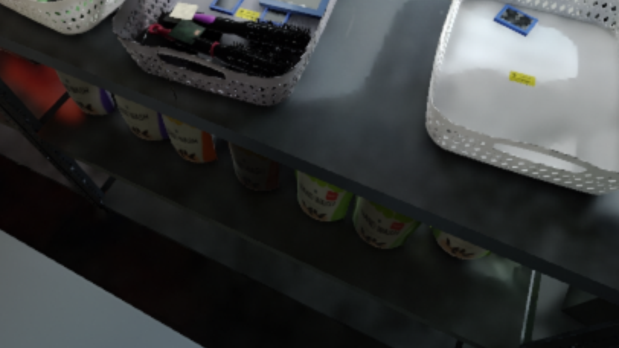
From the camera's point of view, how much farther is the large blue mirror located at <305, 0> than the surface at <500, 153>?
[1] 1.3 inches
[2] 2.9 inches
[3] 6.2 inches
3
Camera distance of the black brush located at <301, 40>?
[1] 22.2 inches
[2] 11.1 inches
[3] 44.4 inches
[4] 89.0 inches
1
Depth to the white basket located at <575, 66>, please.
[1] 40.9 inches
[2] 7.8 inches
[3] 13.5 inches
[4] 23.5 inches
4
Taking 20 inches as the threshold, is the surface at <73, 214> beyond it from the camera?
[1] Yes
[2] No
1
